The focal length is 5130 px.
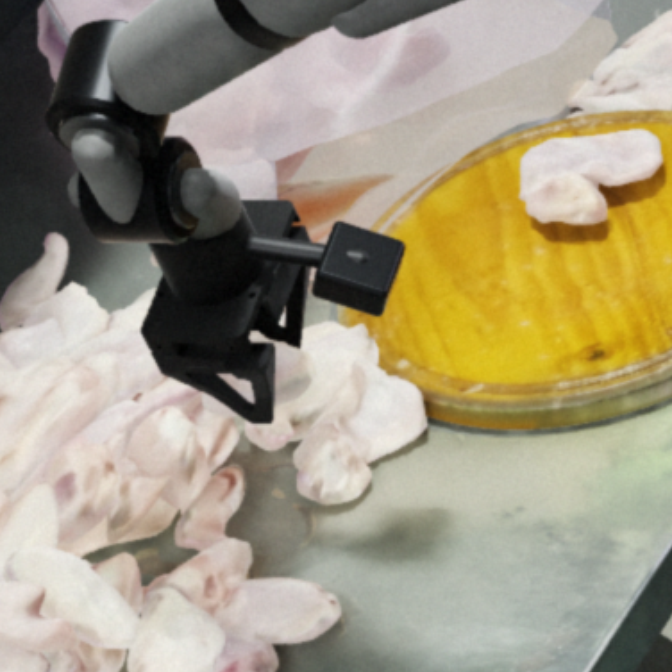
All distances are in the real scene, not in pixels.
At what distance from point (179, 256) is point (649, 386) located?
0.999ft

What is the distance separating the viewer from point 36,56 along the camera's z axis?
3.459 metres

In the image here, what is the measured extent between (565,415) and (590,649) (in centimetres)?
20.3

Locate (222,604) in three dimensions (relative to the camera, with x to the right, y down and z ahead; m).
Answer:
(-0.064, 0.151, 2.882)

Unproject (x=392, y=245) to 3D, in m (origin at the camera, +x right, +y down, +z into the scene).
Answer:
(0.031, -0.050, 2.827)

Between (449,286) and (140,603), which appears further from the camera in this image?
(449,286)

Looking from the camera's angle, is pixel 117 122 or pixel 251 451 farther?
pixel 251 451

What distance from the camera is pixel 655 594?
9.324ft

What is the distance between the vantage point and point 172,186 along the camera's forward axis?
2752 millimetres

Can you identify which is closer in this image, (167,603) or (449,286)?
(167,603)

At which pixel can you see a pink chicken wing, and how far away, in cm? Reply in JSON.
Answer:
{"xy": [295, 613], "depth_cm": 286.0}

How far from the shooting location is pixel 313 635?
2854 mm

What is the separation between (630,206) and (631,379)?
6.95 inches

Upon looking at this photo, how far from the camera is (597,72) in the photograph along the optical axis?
322.4cm

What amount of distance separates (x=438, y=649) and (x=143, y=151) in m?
0.327

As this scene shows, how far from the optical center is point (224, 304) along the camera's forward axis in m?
2.845

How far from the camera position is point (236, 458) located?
3024 mm

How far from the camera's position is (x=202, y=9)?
2625 mm
